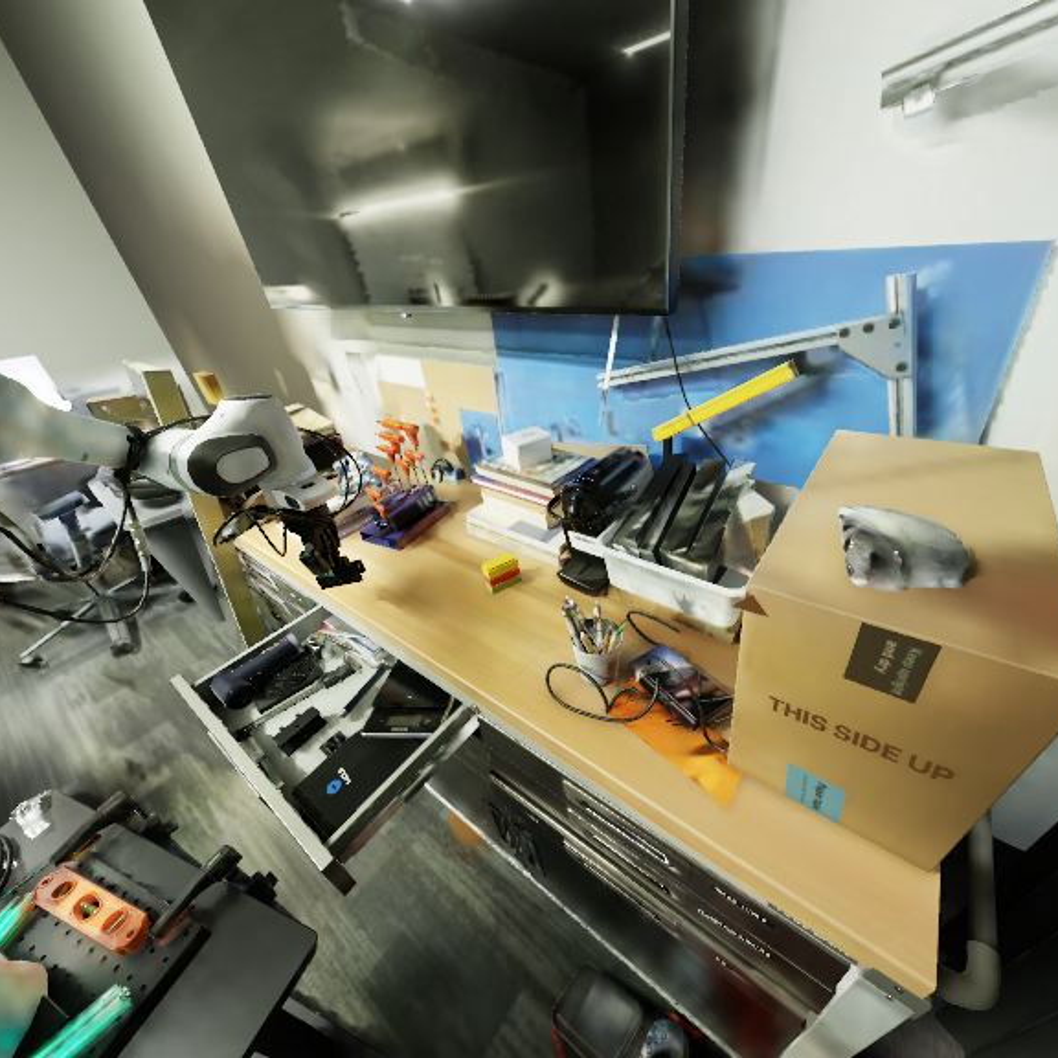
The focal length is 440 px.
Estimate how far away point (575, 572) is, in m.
0.880
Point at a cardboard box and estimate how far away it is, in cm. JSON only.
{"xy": [884, 641], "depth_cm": 35.6}
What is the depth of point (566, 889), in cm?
98.8
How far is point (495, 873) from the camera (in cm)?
128.7
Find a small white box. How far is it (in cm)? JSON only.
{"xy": [520, 443], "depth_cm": 92.2}
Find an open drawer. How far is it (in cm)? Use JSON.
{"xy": [302, 627], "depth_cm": 101.8}
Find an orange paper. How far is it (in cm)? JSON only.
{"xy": [667, 744], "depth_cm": 60.1}
